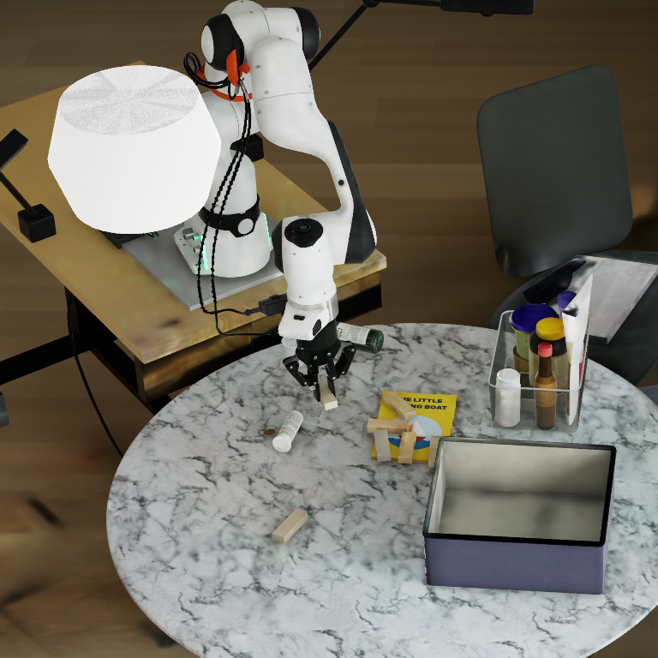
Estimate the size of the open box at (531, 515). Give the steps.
True size ≈ 31.5 cm
Opposite edges: (426, 510), (611, 520)
Size in pixels = √((611 − 426)² + (520 − 510)²) = 185 px
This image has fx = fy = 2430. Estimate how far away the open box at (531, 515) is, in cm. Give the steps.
Distance = focal length × true size / size in pixels = 2430 × 31.5 / 185 = 413.8 cm
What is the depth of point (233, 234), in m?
4.827
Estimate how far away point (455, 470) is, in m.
4.287
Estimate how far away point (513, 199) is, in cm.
534.9
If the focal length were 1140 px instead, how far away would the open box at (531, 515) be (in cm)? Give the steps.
Distance = focal length × true size / size in pixels = 1140 × 31.5 / 185 = 194.1 cm
